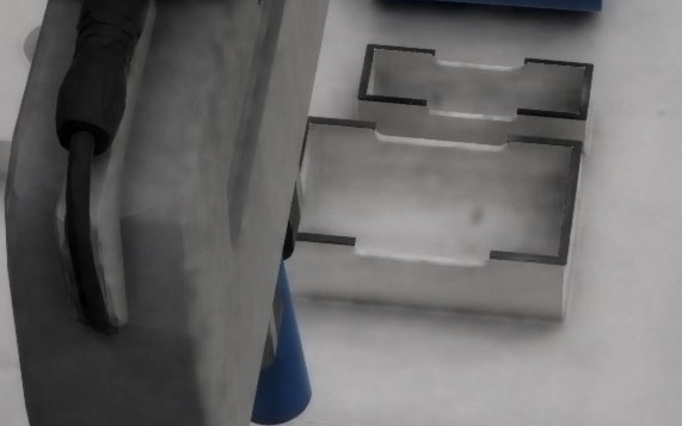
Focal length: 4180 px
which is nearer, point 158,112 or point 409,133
Point 158,112
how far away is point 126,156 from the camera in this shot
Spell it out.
Seven hundred fourteen millimetres
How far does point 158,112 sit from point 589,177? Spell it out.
Two hundred eighty-six millimetres
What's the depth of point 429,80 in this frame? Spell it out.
One thousand seven millimetres
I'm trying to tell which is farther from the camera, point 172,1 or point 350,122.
Point 350,122
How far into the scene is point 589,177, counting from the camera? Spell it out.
Nine hundred ninety-one millimetres
